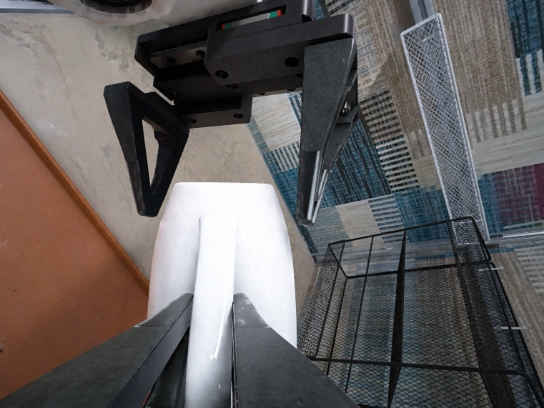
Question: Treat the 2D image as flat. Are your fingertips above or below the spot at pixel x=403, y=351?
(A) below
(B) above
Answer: B

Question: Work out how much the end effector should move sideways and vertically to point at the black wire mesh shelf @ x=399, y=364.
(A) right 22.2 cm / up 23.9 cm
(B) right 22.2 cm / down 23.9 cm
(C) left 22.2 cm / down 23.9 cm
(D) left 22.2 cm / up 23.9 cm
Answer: B

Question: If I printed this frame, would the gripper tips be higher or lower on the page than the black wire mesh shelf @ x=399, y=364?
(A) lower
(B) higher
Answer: B

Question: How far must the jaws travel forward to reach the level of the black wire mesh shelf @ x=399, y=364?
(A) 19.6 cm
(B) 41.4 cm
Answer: A

